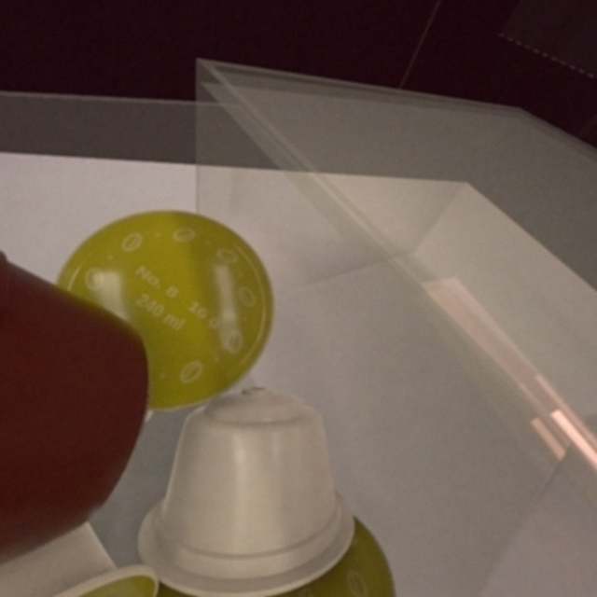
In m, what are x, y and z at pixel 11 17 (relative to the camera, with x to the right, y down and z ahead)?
(-0.679, -0.666, 0.690)

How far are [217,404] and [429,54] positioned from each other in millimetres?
1464

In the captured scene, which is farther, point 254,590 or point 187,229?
point 187,229

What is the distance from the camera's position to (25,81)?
2.546ft

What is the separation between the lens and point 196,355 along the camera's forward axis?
3.00 inches

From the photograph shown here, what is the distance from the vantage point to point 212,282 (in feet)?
0.27

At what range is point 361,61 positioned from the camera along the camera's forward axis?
101.1cm

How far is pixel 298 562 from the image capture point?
0.06 m

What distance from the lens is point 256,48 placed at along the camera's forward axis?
0.95 meters

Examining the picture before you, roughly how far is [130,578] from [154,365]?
0.130ft

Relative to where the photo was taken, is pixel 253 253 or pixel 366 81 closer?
pixel 253 253

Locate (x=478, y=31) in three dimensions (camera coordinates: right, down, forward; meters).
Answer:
(0.636, -0.947, 1.033)

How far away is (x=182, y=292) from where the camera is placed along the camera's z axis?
0.08m

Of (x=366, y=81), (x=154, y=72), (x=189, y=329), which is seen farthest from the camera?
(x=366, y=81)

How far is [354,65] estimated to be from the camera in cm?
101.6

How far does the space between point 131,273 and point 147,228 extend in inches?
0.59

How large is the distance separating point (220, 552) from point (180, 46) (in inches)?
47.94
